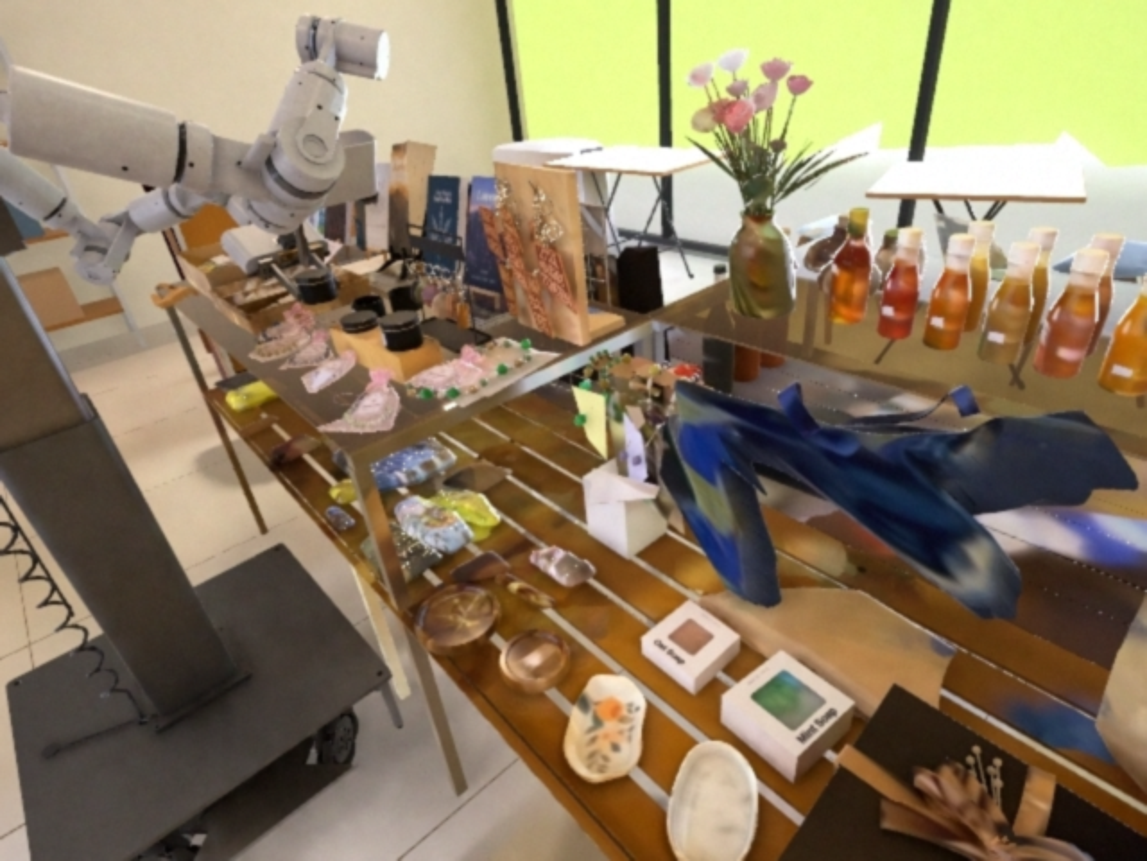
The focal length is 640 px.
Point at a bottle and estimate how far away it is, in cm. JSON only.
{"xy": [1074, 321], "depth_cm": 83.5}
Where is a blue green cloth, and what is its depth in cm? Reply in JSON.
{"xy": [705, 443], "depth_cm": 85.4}
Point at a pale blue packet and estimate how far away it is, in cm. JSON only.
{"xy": [422, 513], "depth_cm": 119.5}
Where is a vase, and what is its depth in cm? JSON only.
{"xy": [762, 243], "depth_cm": 107.8}
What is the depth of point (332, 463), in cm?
144.4
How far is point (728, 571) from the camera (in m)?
0.922
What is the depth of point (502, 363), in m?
1.080
